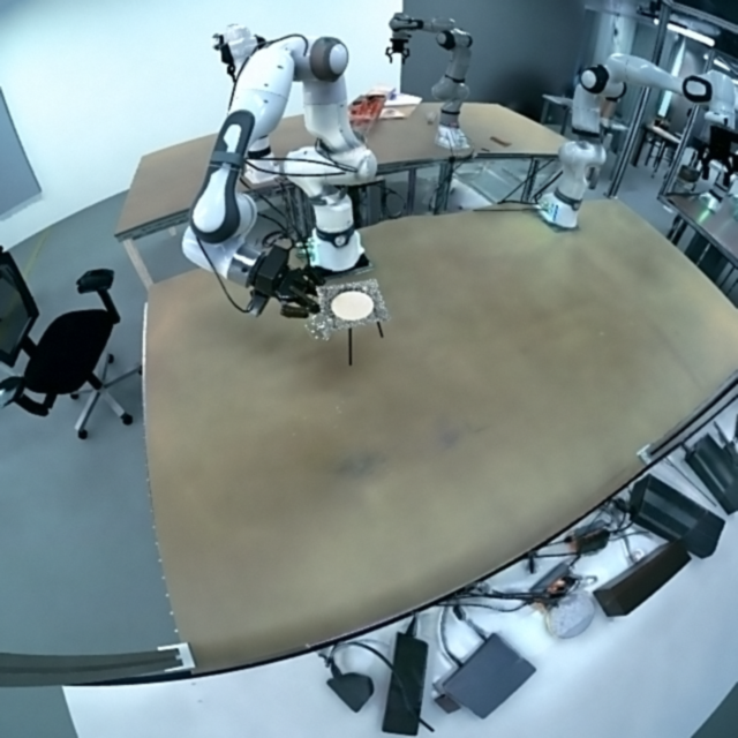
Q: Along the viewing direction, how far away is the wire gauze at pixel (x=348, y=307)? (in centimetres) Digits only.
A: 70.5
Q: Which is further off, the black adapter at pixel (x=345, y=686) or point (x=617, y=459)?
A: point (x=617, y=459)
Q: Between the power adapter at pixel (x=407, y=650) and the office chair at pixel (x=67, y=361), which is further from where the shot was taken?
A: office chair
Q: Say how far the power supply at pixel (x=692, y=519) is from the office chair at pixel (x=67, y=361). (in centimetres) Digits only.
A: 232.4
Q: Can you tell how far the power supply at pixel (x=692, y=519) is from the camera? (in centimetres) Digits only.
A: 62.5
